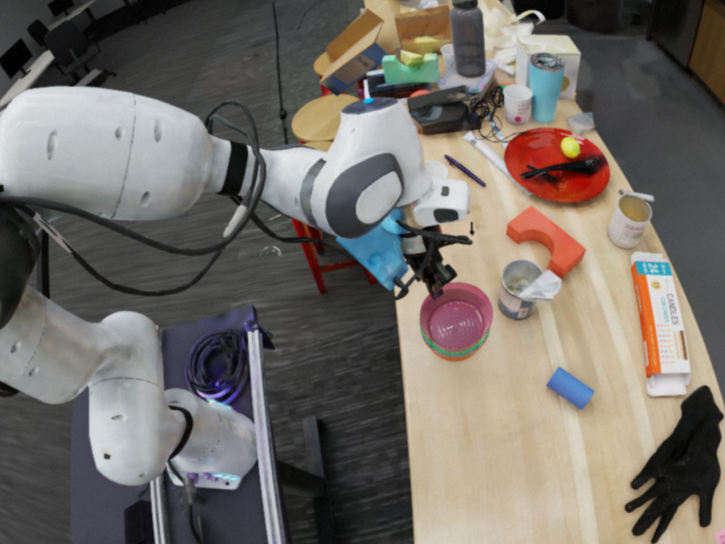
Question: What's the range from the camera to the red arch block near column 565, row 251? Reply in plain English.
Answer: The camera is 739mm from the red arch block near column 565, row 251.

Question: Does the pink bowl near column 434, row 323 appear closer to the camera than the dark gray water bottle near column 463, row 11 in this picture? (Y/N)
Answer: Y

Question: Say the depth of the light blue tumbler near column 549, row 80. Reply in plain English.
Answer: That's 876mm.

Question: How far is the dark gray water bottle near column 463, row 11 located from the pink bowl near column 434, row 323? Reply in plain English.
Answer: Close to 784mm.

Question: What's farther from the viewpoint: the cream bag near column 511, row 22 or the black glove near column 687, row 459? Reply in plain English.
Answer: The cream bag is deeper.

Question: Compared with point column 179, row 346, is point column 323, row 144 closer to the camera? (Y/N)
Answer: N

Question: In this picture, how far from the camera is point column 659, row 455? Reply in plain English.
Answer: Roughly 513mm.

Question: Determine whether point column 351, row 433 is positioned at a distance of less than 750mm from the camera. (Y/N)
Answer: N

